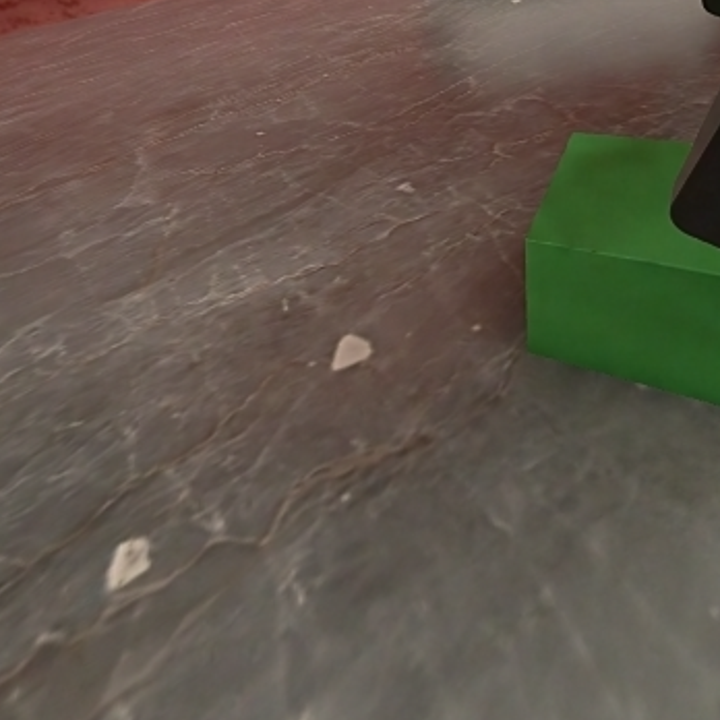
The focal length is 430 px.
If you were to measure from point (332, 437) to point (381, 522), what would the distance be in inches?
0.72

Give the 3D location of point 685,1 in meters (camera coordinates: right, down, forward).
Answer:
(0.158, -0.175, 0.144)

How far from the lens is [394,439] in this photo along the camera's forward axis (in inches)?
3.27

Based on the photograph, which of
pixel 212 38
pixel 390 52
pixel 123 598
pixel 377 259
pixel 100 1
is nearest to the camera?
pixel 123 598

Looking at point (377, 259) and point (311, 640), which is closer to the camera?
point (311, 640)

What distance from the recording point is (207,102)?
20.2cm

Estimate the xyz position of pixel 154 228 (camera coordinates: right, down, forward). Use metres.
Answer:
(-0.061, -0.045, 0.148)

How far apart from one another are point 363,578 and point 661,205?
7.2 cm

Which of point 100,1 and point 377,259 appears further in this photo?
point 100,1

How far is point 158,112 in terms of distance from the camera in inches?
8.18

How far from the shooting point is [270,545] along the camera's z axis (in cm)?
8.2

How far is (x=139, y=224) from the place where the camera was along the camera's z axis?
15.2cm

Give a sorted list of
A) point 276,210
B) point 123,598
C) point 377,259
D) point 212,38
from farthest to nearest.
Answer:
point 212,38, point 276,210, point 377,259, point 123,598

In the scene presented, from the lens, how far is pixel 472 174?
0.118 m

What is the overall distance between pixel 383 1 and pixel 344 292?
0.853 feet

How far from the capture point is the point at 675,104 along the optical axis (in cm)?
10.7

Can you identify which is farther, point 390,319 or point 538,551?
point 390,319

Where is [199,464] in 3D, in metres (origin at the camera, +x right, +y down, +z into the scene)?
(-0.027, 0.017, 0.095)

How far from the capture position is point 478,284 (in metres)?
0.095

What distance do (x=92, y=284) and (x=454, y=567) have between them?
12.4 centimetres

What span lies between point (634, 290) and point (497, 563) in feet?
0.148

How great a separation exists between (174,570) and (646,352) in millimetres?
84

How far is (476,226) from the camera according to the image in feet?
0.345
